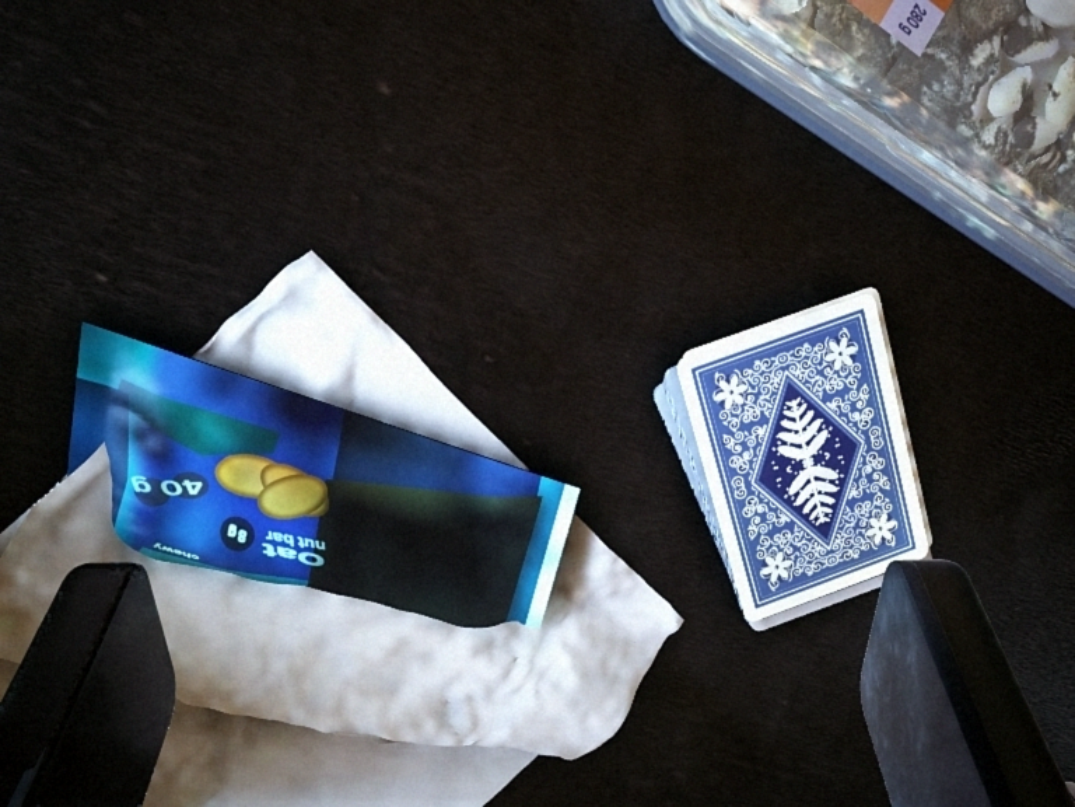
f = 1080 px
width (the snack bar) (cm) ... 5.3
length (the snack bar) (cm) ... 14.3
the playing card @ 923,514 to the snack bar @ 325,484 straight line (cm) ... 18.6
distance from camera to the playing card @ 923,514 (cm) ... 34.2
